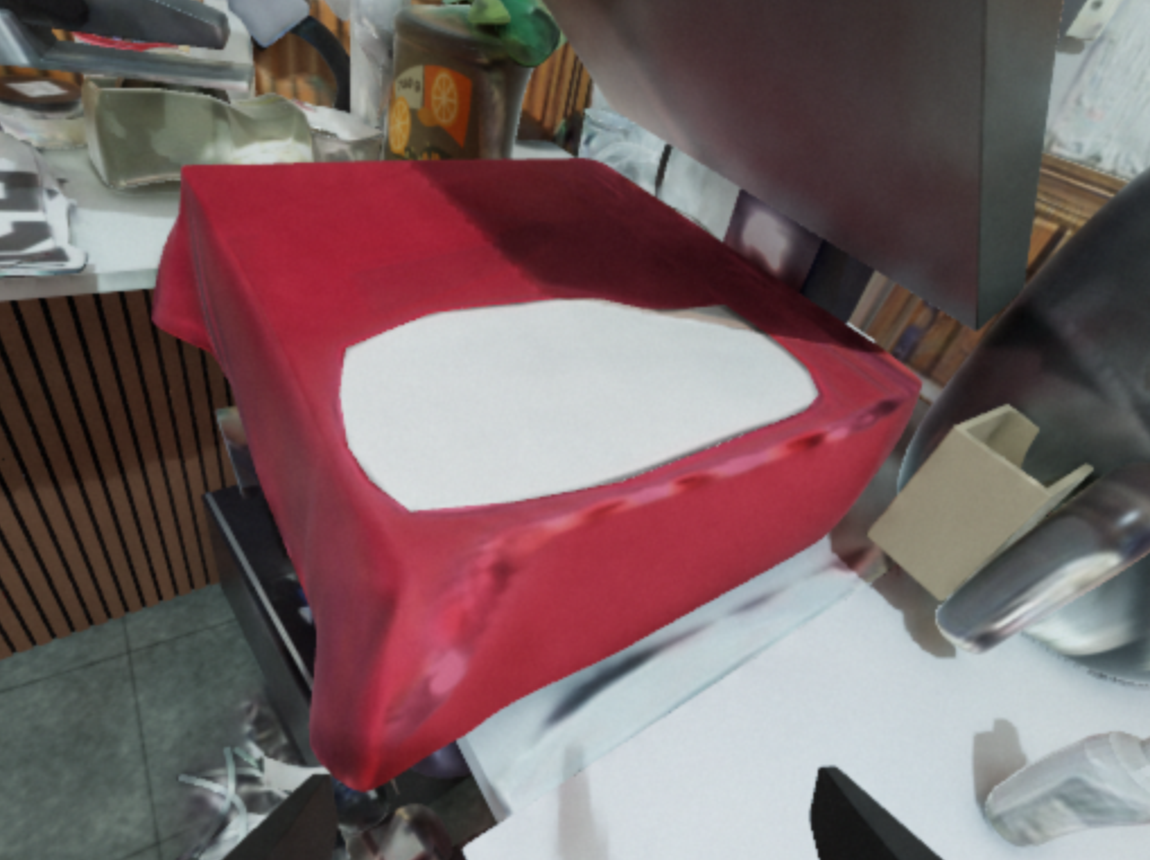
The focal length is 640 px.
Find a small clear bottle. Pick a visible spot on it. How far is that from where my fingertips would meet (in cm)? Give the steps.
Where the fingertips would meet: pixel (572, 793), depth ≈ 11.8 cm
Small clear bottle: pixel (1110, 775), depth ≈ 27.8 cm
Forward = object depth − fingertip depth = 27.8 − 11.8 = 16.0 cm
Right of the fingertips ≈ 23.7 cm
Down from the fingertips ≈ 7.8 cm
Total distance = √(forward² + right² + down²) = √(16.0² + 23.7² + 7.8²) = 29.6 cm
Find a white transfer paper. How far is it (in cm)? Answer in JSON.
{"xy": [541, 378], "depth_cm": 34.9}
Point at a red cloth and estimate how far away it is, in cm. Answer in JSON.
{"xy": [401, 247], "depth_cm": 42.7}
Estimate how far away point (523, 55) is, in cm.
63.0
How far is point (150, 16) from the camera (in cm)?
39.1
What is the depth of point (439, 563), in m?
0.251
